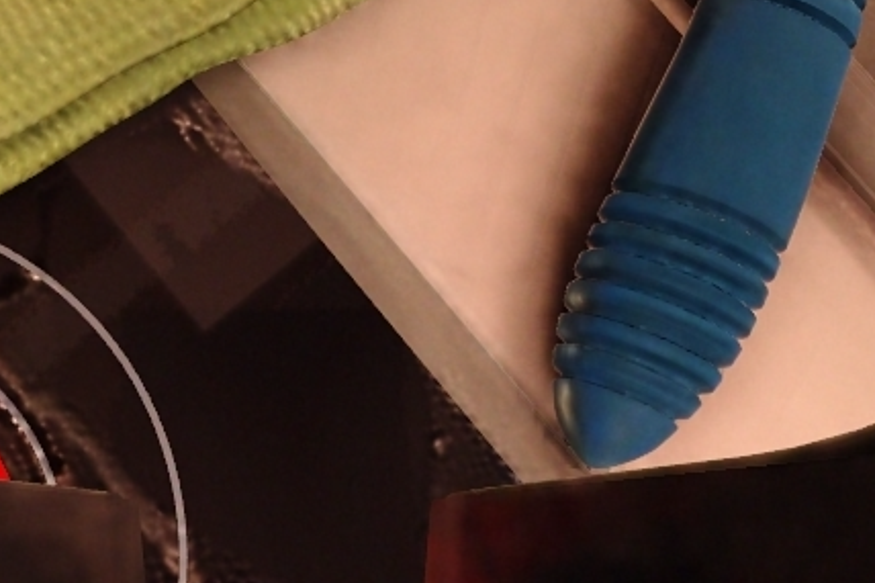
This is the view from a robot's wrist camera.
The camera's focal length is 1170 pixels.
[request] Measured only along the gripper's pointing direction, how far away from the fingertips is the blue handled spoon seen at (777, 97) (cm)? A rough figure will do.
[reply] 7 centimeters
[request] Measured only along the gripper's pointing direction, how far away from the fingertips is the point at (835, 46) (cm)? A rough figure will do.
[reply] 7 centimeters
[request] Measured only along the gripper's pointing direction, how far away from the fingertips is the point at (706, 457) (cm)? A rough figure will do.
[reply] 5 centimeters
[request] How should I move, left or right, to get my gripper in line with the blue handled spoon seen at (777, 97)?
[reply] right
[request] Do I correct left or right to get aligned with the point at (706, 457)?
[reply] right
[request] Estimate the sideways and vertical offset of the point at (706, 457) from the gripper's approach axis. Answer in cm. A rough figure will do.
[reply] right 6 centimeters and down 3 centimeters
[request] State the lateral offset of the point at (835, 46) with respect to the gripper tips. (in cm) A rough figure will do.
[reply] right 7 centimeters
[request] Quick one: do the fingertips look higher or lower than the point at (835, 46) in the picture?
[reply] lower
